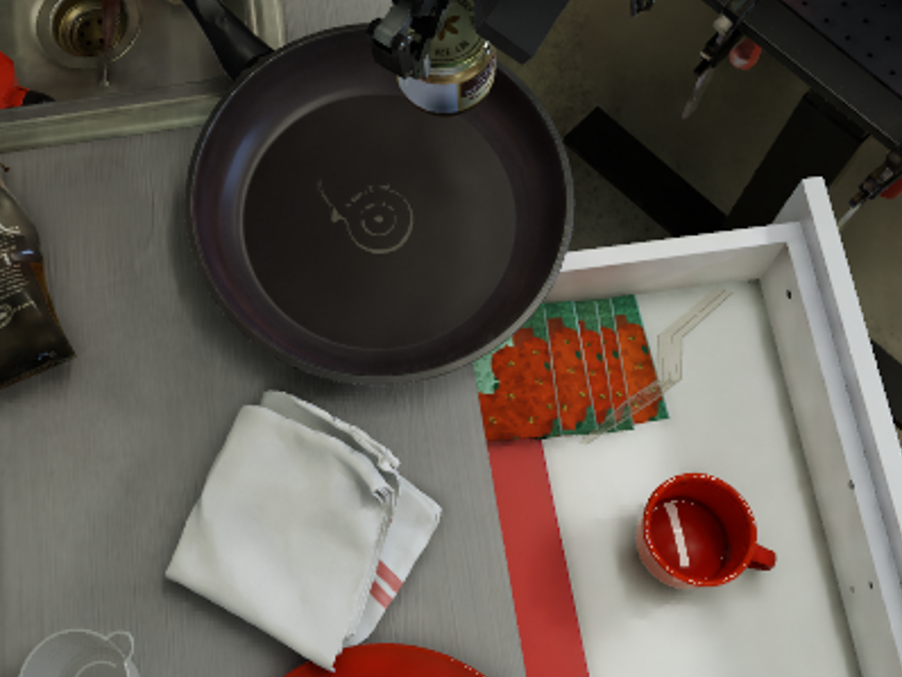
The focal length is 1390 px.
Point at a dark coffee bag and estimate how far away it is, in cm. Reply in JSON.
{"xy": [10, 263], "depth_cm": 116.9}
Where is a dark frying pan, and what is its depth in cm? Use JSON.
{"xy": [411, 223], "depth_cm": 116.7}
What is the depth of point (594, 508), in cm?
123.9
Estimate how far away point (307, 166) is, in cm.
119.8
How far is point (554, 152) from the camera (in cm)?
112.9
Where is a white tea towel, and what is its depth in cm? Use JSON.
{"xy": [334, 510], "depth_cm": 103.0}
